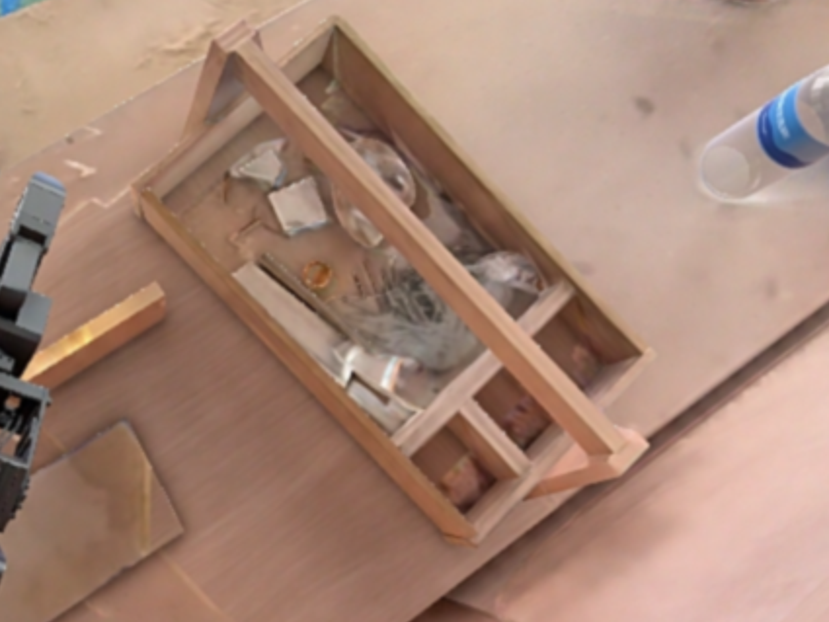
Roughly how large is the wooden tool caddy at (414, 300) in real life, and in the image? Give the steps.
Physical size ≈ 50.3 cm
Opposite edges: (201, 74), (588, 484)
Apparent size = √((588 − 201)² + (484 − 74)²) = 564 px
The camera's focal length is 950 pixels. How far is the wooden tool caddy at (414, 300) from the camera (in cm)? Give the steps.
Distance = focal length × physical size ÷ apparent size = 950 × 50.3 ÷ 564 = 84.7 cm
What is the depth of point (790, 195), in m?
1.108
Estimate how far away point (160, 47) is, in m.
1.531
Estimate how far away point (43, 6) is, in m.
1.523
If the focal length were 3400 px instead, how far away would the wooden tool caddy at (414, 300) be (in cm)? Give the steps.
Distance = focal length × physical size ÷ apparent size = 3400 × 50.3 ÷ 564 = 303.2 cm
